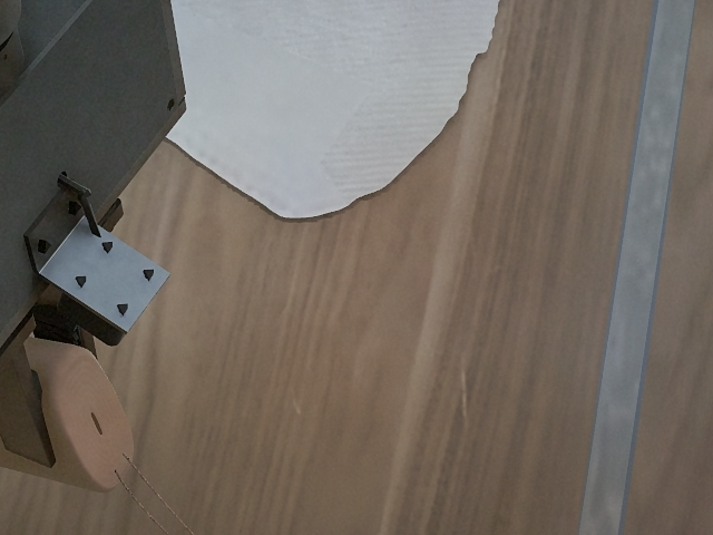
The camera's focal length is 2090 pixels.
In this picture, how far from the camera is the spot at pixel (x=269, y=48) in cm?
Answer:
approximately 92.2 cm
In this picture, how far from the camera is the spot at pixel (x=355, y=161) in cm?
Answer:
approximately 91.1 cm
How far is the spot at pixel (x=595, y=163) from the spot at pixel (x=269, y=48) in cm?
Answer:
approximately 15.4 cm
